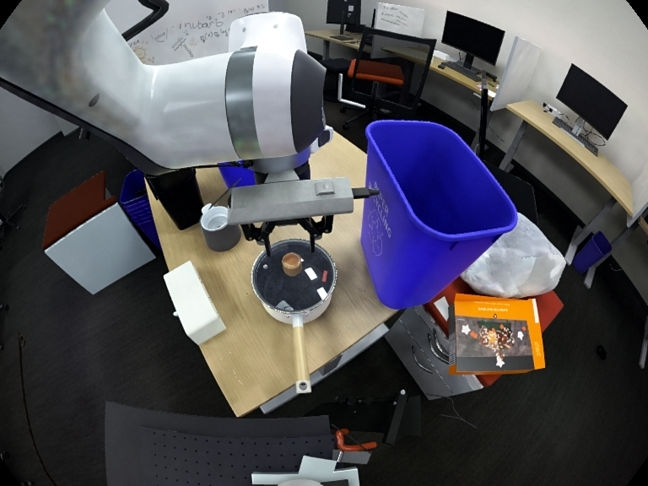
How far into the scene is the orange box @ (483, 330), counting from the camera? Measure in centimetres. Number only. 68
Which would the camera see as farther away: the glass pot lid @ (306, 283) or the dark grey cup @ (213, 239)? dark grey cup
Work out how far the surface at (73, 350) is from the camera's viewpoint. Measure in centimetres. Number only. 103
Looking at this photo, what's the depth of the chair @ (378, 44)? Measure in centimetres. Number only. 163
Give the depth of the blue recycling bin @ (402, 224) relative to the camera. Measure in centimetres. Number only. 37
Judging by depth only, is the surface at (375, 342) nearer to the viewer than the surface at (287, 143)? No
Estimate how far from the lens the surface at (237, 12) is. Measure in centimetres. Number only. 81
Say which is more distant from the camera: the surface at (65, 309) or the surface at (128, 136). surface at (65, 309)
